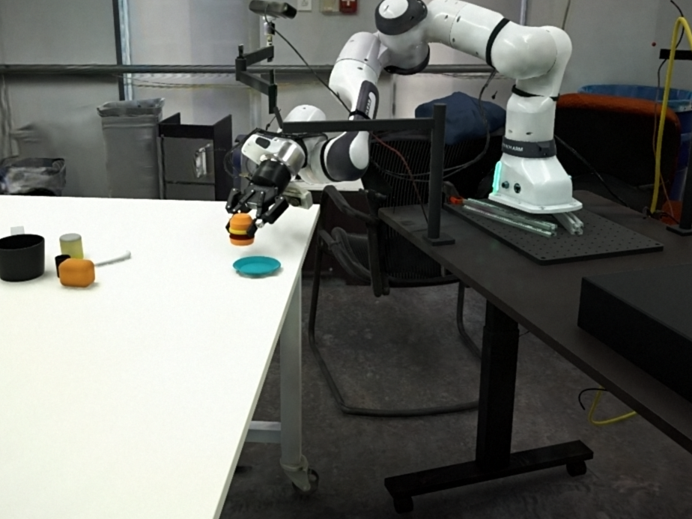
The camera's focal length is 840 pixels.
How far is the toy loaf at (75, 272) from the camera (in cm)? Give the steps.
Actual size: about 6.5 cm
Opposite edges: (59, 272), (95, 272)
Apparent size = 95 - 59 = 36 px
Distance = focal length * actual size / apparent size = 840 * 6.5 / 36 = 151.7 cm
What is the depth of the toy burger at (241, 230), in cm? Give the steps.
Actual size: about 6.8 cm
Opposite edges: (241, 213), (241, 246)
Apparent size = 246 - 213 = 33 px
Distance = focal length * actual size / apparent size = 840 * 6.8 / 33 = 173.1 cm
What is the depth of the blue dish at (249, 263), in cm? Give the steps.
Actual size: about 9.7 cm
Opposite edges: (232, 265), (280, 265)
Apparent size = 280 - 232 = 48 px
Distance = focal length * actual size / apparent size = 840 * 9.7 / 48 = 169.7 cm
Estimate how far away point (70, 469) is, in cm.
102.5
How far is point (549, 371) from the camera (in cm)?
301.9
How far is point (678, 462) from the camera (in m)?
2.478
